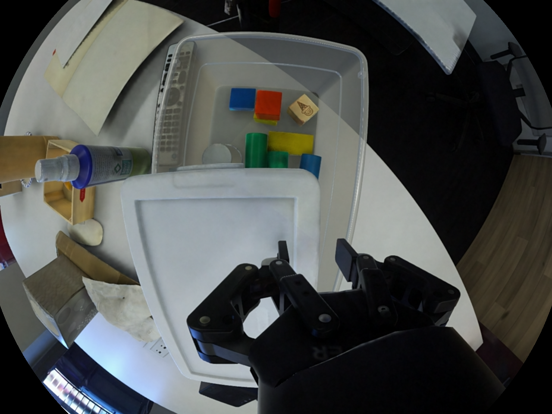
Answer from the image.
How far is it from the open book near 108,70 over to the spot at 301,312 in millimetres? Digits only.
418
depth from camera for the chair near 466,105
[millimetres] Digits only.
804
Tell me the distance from the viewpoint to the crumpled paper towel near 130,318. [millimetres] Digits only.
261
Tell me how far into the scene the open book near 108,70 sits, measured from the camera. [millimetres] Digits only.
198
